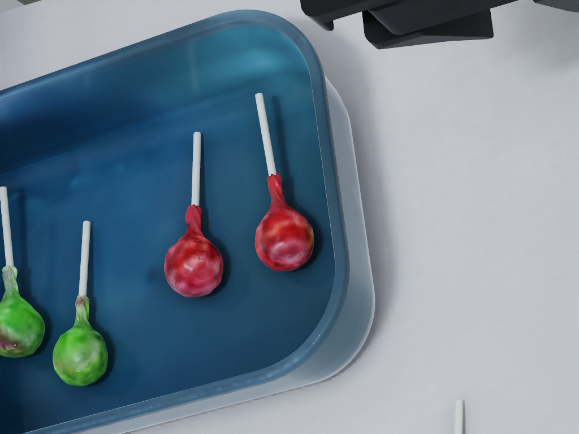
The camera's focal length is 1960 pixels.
Query: What is the depth value of the red lollipop at 280,241? Use a full sentence.
Result: From the viewpoint of this photo, the red lollipop at 280,241 is 86.2 cm away.
Query: Estimate, in the real 3D scene, the distance from the red lollipop at 280,241 to the green lollipop at 74,352. Use a full sentence.
Result: Going straight from the red lollipop at 280,241 to the green lollipop at 74,352 covers 11.3 cm.
Query: please estimate depth for point 154,71
Use a full sentence.
Result: The camera is separated from point 154,71 by 89.9 cm.
